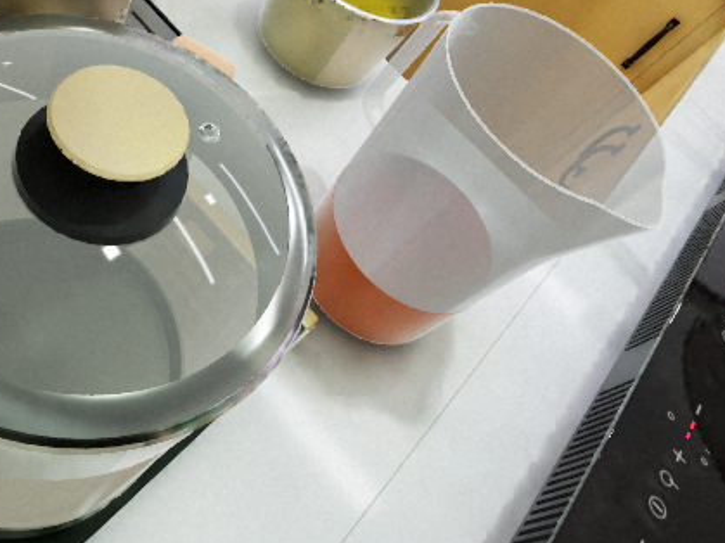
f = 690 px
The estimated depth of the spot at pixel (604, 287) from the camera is 64.3 centimetres.
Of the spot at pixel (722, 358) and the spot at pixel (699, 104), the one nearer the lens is the spot at pixel (722, 358).
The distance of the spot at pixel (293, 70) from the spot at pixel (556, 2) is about 102.9 centimetres.
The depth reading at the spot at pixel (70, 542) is 32.2 centimetres.
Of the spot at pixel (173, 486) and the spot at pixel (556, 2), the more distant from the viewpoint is the spot at pixel (556, 2).
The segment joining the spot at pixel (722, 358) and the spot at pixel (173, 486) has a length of 35.1 centimetres.
